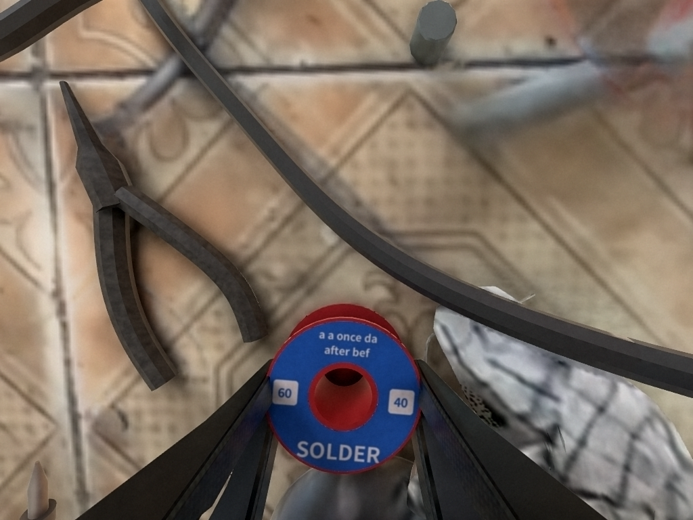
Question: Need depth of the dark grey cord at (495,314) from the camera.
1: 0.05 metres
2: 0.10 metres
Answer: 1

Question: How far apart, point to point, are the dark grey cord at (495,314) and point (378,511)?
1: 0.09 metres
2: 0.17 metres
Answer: 1

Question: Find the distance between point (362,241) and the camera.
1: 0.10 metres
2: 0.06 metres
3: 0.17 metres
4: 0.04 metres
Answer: 2

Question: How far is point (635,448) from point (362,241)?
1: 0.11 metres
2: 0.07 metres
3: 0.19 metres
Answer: 1

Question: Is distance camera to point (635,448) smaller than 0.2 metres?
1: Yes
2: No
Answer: 1

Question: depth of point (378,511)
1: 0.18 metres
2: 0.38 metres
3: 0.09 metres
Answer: 3

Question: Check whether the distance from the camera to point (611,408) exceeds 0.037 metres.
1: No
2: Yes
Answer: 2

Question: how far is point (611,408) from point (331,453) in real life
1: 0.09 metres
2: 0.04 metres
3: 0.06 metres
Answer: 1

